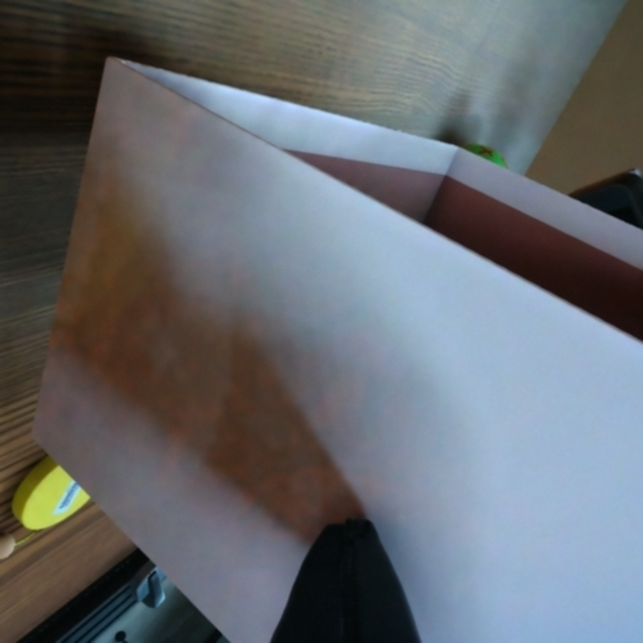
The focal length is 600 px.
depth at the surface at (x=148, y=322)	4.6 inches
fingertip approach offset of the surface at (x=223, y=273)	1.0 inches
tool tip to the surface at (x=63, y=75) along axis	4.4 inches
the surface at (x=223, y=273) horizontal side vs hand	Left
